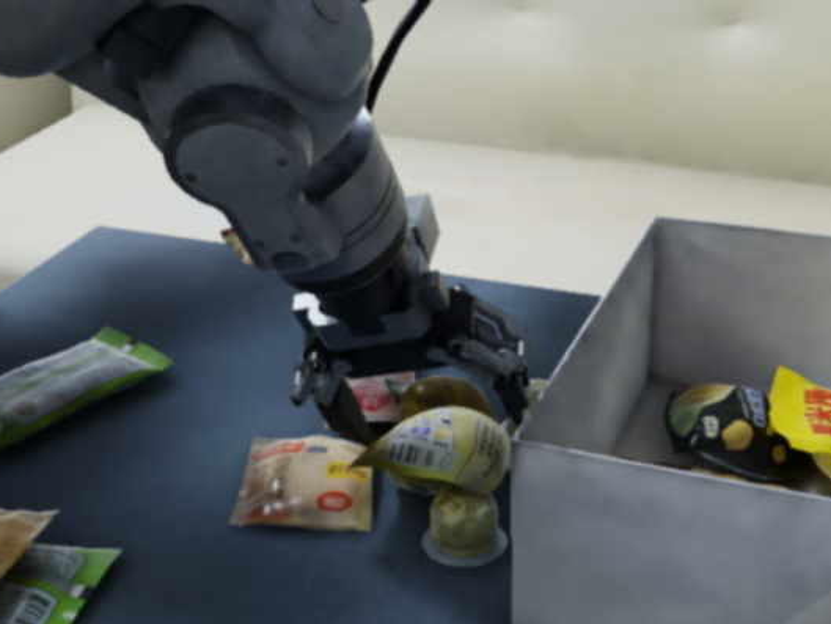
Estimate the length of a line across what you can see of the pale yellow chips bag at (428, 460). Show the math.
Real size ≈ 5.0 cm
Endpoints: (428, 410), (428, 495)
Apparent size = 495 - 410 = 85 px
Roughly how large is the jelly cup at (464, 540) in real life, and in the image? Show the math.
Real size ≈ 4.3 cm
Endpoints: (458, 567), (477, 492)
Apparent size = sqrt((477 - 458)^2 + (567 - 492)^2) = 77 px
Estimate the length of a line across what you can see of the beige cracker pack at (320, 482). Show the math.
Real size ≈ 7.9 cm
Endpoints: (243, 478), (370, 485)
Apparent size = sqrt((370 - 243)^2 + (485 - 478)^2) = 127 px
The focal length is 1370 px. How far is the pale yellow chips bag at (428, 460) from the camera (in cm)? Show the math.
Depth = focal length * real size / apparent size = 1370 * 5.0 / 85 = 80.6 cm
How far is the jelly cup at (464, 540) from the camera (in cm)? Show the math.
Depth = focal length * real size / apparent size = 1370 * 4.3 / 77 = 76.5 cm
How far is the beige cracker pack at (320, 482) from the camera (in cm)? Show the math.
Depth = focal length * real size / apparent size = 1370 * 7.9 / 127 = 85.2 cm
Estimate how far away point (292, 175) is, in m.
0.54
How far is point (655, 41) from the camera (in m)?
1.95
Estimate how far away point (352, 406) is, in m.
0.79
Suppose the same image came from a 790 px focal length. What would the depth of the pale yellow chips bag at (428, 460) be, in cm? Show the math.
Depth = focal length * real size / apparent size = 790 * 5.0 / 85 = 46.5 cm
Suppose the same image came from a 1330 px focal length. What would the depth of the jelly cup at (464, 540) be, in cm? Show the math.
Depth = focal length * real size / apparent size = 1330 * 4.3 / 77 = 74.3 cm
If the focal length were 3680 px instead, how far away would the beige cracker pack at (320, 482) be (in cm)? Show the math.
Depth = focal length * real size / apparent size = 3680 * 7.9 / 127 = 228.9 cm
